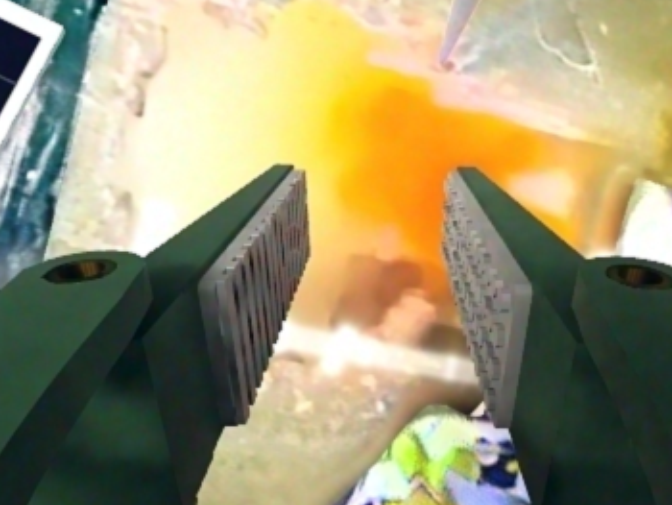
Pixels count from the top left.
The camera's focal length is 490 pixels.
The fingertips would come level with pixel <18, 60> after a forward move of 12.2 cm.
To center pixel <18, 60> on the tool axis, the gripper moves 16.0 cm left and 3.4 cm up.
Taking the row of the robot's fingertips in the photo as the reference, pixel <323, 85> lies above it.
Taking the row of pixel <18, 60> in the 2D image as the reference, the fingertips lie below it.
